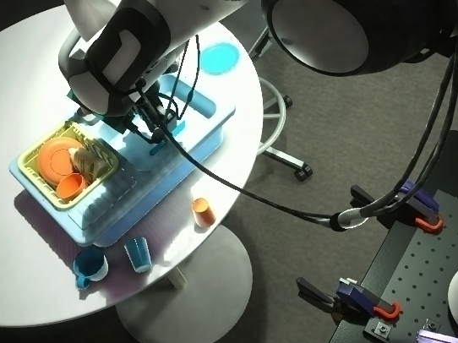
Operator: Compute the depth of the orange cup @ column 200, row 215 in camera coordinates. (Unit: centimetres) Leave out the unit.
Robot: 84.3
Operator: How wide is the blue mug where the fingers would close on it? (Unit: centimetres) Leave out the unit.
Robot: 5.9
Operator: Which sits in front relative to the camera, the turquoise plate @ column 223, row 59 or the blue mug?
Robot: blue mug
Operator: Depth to the yellow dish rack @ column 28, row 155, please. (Unit: centimetres) Leave out the unit.
Robot: 91.2
